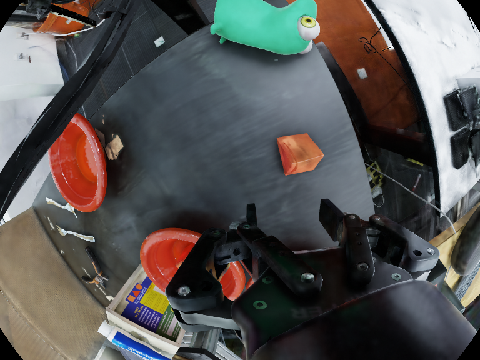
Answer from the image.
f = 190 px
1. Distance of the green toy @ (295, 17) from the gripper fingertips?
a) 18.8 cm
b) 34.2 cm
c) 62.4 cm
a
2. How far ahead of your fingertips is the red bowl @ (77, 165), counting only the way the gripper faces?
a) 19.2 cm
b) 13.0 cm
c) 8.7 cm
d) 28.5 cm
b
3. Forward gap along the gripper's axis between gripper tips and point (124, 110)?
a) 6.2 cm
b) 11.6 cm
b
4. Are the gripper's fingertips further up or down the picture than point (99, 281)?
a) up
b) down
a
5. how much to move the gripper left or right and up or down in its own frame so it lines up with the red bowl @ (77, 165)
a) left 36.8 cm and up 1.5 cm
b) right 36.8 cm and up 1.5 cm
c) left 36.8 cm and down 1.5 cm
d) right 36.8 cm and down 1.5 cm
a
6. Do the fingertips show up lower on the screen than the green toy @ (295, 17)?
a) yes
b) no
a
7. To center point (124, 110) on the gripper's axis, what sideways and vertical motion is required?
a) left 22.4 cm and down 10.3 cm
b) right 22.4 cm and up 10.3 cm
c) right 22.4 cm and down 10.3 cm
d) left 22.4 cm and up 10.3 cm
d
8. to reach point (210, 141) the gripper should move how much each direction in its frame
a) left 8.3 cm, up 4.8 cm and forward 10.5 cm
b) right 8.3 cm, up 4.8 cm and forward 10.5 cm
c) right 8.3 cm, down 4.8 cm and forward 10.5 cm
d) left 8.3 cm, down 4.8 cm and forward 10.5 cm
a
